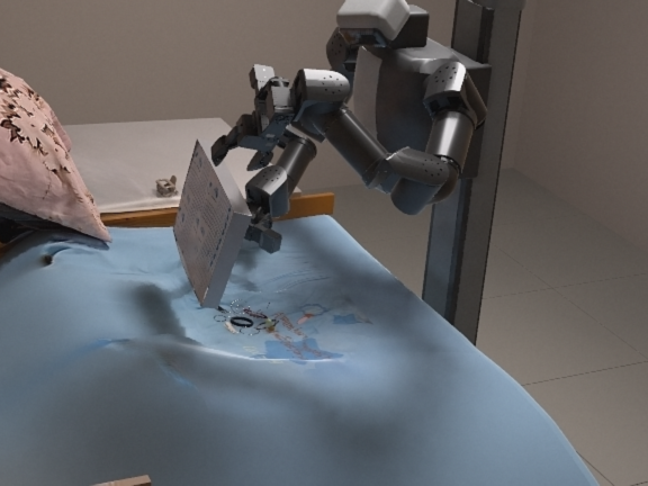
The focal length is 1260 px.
Which has the larger distance to the camera, the surface at x=155, y=439 or the surface at x=218, y=197?
surface at x=218, y=197

Could you figure out which of the surface at x=218, y=430 and the surface at x=316, y=304 is farther away?
surface at x=316, y=304

How much distance separates the camera from the shallow rectangular tray at x=221, y=234? Give it in metres. Leave out the unit.
2.71

How far does the camera sit from the surface at x=343, y=279? Give it in metres. Leave out the unit.
3.13

What's the range from the camera to the surface at x=476, y=413? Give it in metres. Leave out the unit.
2.61

